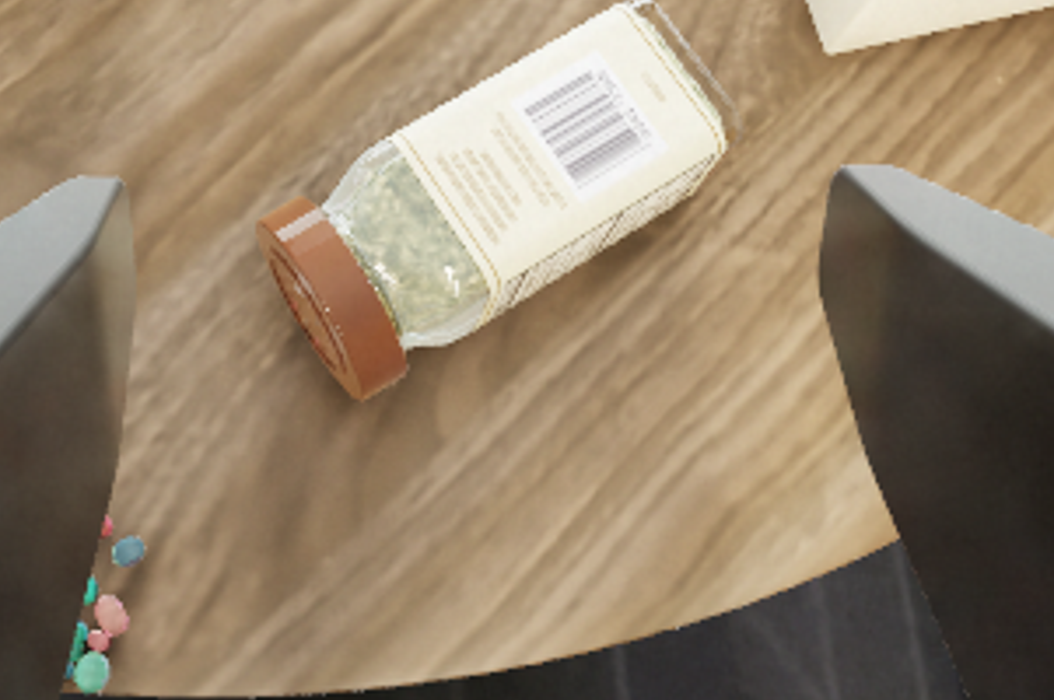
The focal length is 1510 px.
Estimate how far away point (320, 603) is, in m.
0.342
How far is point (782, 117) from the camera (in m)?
0.386
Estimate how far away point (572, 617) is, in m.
0.343
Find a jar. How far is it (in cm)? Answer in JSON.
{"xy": [572, 117], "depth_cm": 33.7}
